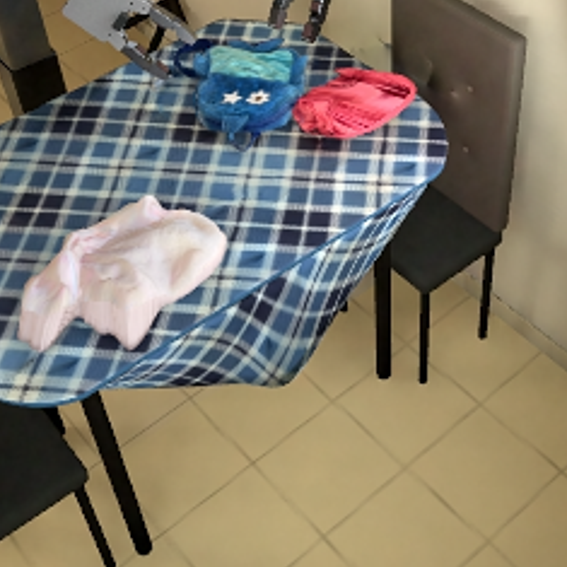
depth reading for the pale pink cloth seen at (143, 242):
2.08 meters
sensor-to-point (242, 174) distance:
2.27 meters
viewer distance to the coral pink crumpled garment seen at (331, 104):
2.34 meters
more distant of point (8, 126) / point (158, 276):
Point (8, 126)
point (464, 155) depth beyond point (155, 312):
0.60 meters
